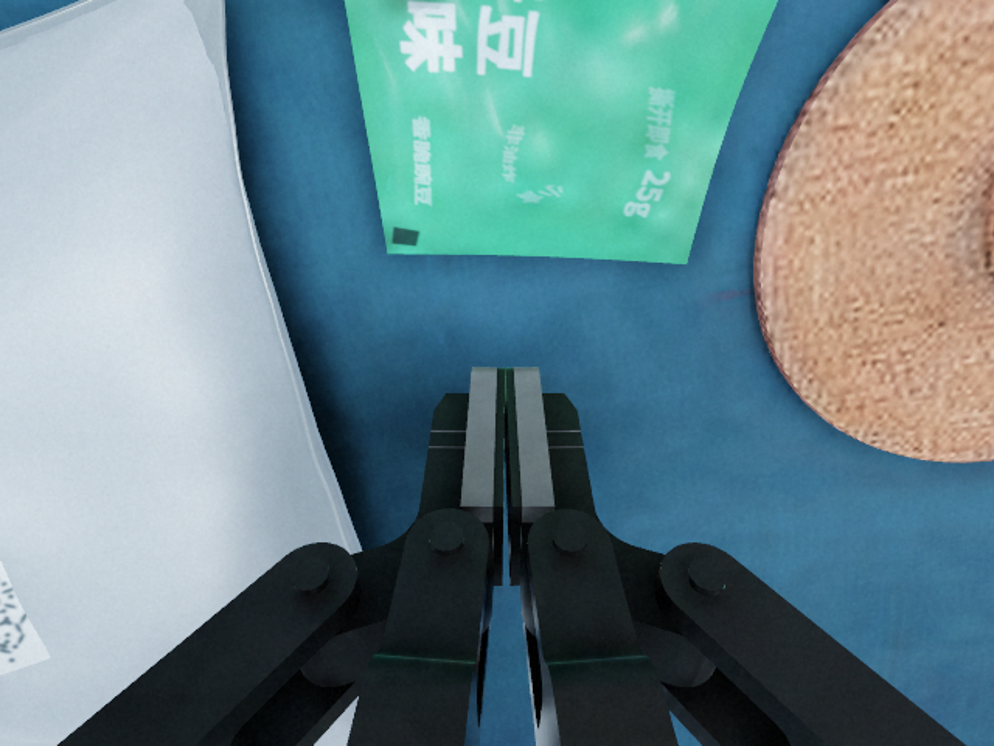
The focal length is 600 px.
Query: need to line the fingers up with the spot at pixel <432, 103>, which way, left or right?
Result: For the spot at pixel <432, 103>, it's left.
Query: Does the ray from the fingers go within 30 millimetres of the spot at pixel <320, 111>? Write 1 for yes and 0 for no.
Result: 0
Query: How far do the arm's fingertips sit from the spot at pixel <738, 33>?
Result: 95 millimetres in a straight line.
